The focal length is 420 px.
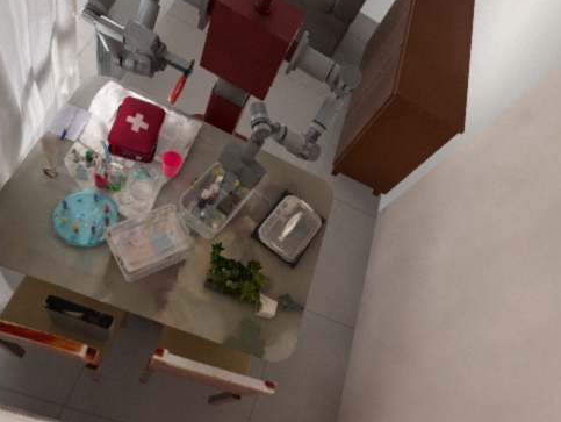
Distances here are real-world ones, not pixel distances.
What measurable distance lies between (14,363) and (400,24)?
2.706 meters

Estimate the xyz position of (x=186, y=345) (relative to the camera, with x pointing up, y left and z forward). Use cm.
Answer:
(-52.0, 36.2, 162.5)

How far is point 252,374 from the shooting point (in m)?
2.119

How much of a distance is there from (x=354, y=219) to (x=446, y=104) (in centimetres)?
90.9

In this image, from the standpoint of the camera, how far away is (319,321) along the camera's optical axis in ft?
7.781

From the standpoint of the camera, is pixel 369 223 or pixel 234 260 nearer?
pixel 234 260

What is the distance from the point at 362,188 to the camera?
9.551ft

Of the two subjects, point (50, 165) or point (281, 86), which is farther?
point (281, 86)

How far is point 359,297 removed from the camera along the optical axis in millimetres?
2529

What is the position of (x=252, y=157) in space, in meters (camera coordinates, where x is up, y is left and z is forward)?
(0.163, 0.084, 1.313)

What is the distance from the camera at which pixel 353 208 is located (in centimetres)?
280.8

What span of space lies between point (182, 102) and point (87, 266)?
5.192 ft

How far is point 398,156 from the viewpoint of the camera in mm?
2513

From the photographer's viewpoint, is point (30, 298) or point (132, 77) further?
point (132, 77)

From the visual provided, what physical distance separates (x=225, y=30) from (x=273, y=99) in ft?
5.098

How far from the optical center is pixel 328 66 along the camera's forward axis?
1.492m

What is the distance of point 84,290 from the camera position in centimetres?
132.9
